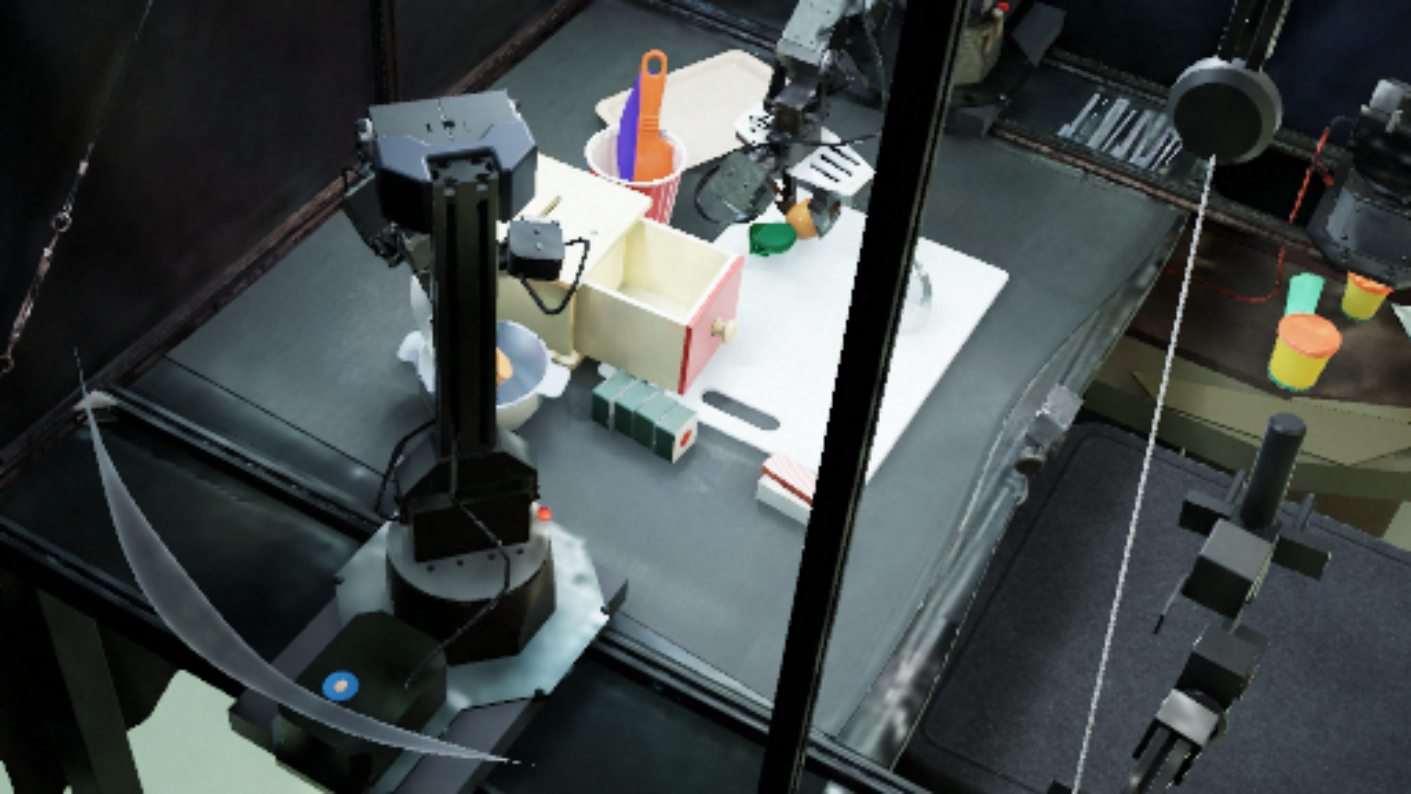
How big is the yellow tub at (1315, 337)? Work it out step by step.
Actual span ≈ 8.8 cm
Edge pixels: (1295, 391), (1314, 314)
Span in the image = √((1314 - 1295)² + (391 - 314)²) = 79 px
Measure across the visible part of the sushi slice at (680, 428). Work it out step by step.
Actual span ≈ 5.4 cm
Edge pixels: (654, 454), (697, 412)
Span in the image = √((697 - 654)² + (454 - 412)²) = 60 px
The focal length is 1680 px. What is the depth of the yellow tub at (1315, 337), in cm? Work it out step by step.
Depth = focal length × actual span / span in the image = 1680 × 8.8 / 79 = 187.1 cm
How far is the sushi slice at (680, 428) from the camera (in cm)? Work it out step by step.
Depth = focal length × actual span / span in the image = 1680 × 5.4 / 60 = 151.2 cm
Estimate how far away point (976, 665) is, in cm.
155.3
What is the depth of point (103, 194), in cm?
143.1
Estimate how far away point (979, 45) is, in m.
1.865
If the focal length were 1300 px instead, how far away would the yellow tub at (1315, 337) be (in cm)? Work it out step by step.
Depth = focal length × actual span / span in the image = 1300 × 8.8 / 79 = 144.8 cm
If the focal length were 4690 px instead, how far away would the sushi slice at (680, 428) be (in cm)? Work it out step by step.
Depth = focal length × actual span / span in the image = 4690 × 5.4 / 60 = 422.1 cm
